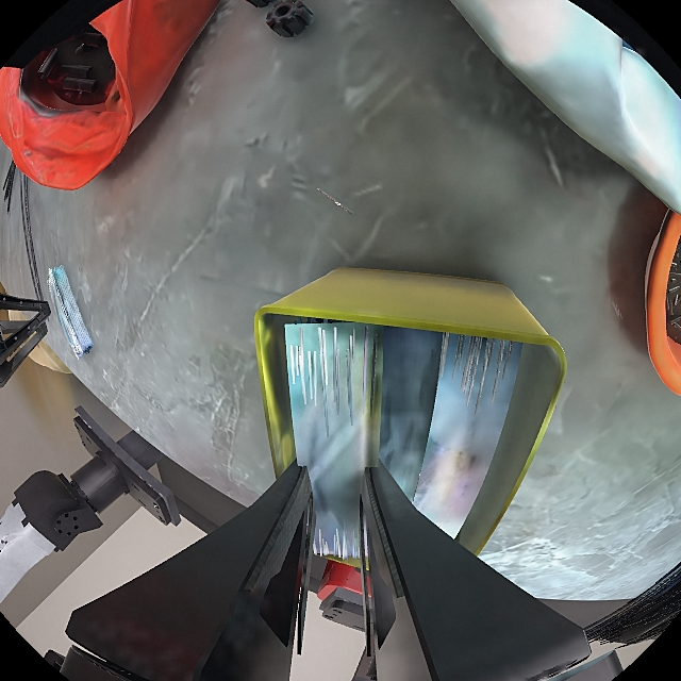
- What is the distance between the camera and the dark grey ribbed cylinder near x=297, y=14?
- 0.072 meters.
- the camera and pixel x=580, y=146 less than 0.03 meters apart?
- no
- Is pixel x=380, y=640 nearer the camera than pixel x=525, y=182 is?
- yes
